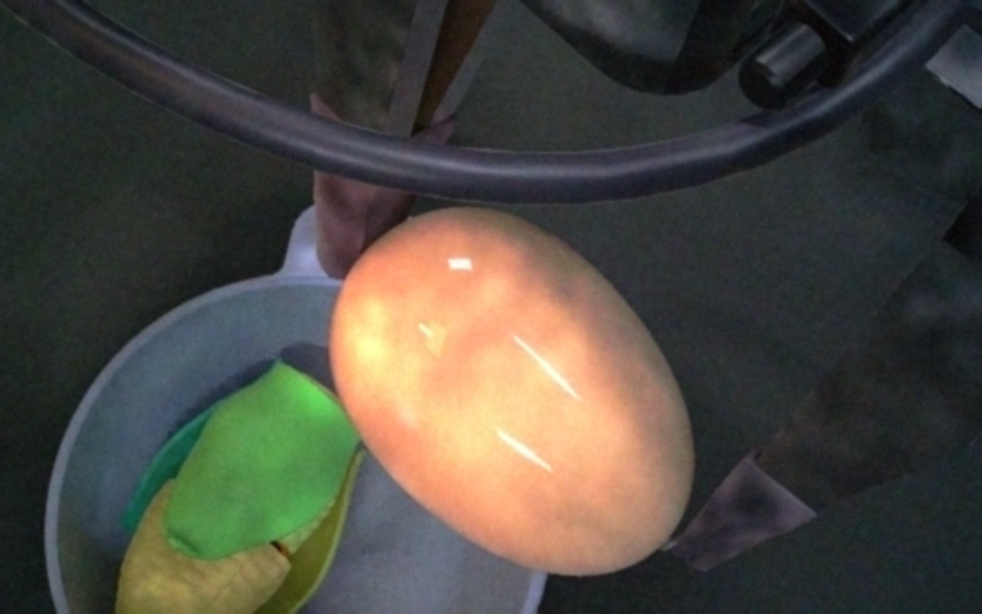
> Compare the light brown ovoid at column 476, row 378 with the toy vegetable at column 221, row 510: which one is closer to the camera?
The light brown ovoid
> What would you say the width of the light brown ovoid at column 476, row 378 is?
Approximately 4 cm
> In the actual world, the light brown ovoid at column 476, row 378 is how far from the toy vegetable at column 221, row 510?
Approximately 29 cm
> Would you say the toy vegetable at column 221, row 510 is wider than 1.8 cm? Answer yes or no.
Yes
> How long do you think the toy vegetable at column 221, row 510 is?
Approximately 5 cm
